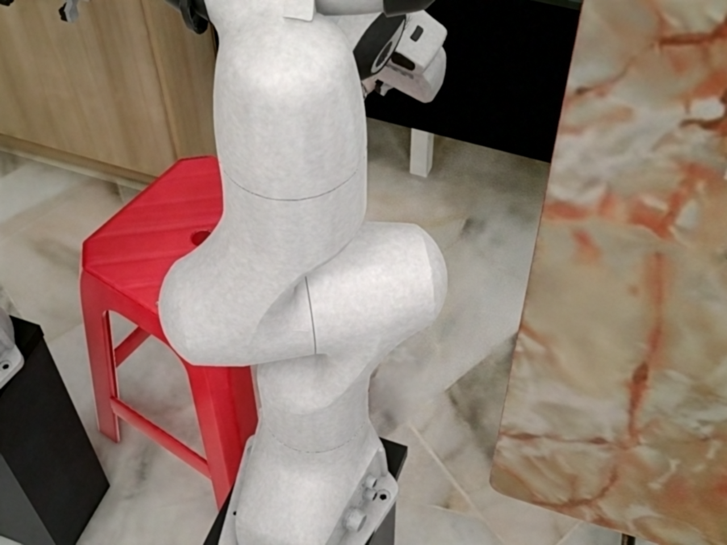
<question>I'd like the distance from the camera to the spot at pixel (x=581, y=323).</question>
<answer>roughly 107.9 cm</answer>
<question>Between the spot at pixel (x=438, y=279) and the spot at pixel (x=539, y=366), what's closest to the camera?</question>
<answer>the spot at pixel (x=438, y=279)</answer>
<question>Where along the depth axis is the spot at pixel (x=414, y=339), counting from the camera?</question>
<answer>roughly 183.7 cm</answer>
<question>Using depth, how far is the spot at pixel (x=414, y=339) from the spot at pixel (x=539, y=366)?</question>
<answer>roughly 69.2 cm</answer>
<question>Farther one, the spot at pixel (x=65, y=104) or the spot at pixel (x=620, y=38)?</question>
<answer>the spot at pixel (x=65, y=104)</answer>
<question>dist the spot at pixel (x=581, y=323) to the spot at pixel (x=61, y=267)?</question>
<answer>roughly 121.0 cm</answer>
